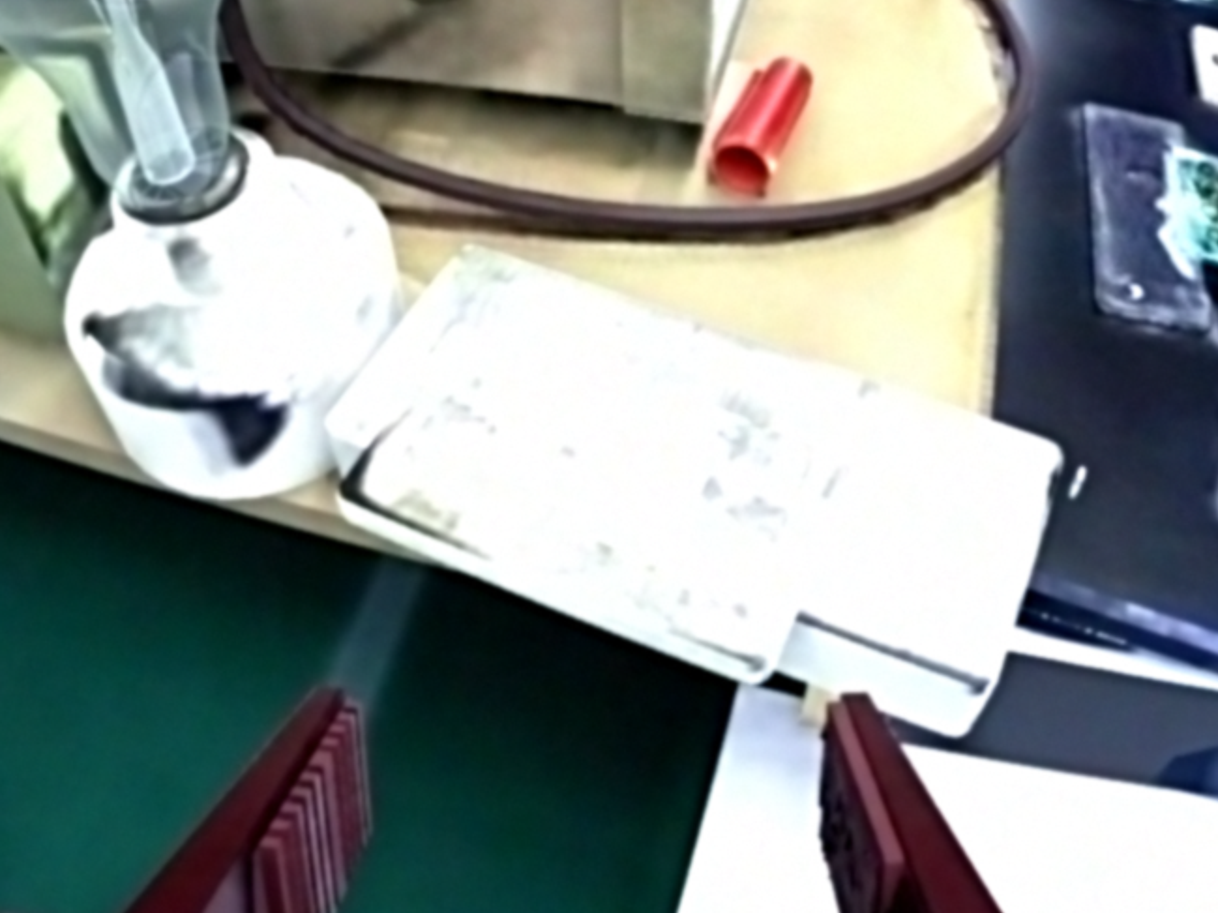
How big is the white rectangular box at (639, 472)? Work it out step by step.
Physical span ≈ 15.1 cm
Opposite edges: (358, 376), (1020, 603)
Apparent span = sqrt((1020 - 358)^2 + (603 - 376)^2) = 700 px
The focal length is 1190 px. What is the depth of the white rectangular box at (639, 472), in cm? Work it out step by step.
Distance from the camera = focal length * physical span / apparent span = 1190 * 15.1 / 700 = 25.7 cm
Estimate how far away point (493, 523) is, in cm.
22.8
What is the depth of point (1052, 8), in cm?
43.7
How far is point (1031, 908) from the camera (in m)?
0.279
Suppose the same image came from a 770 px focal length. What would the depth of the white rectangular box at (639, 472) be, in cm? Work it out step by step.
Distance from the camera = focal length * physical span / apparent span = 770 * 15.1 / 700 = 16.6 cm
